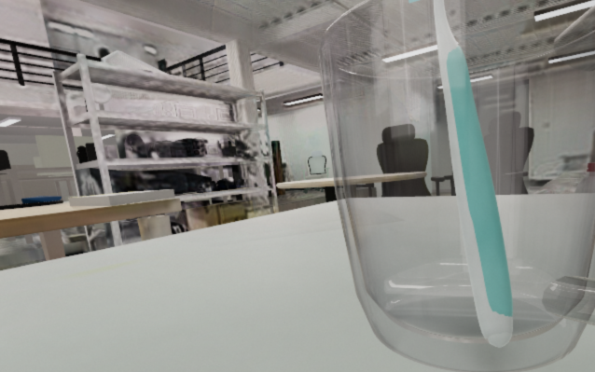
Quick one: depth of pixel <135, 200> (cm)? 109.9 cm
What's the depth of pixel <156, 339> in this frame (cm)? 12.3 cm
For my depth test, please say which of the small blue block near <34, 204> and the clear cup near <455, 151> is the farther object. the small blue block
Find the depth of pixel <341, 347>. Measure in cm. 9.6 cm
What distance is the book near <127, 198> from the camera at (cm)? 108.1 cm
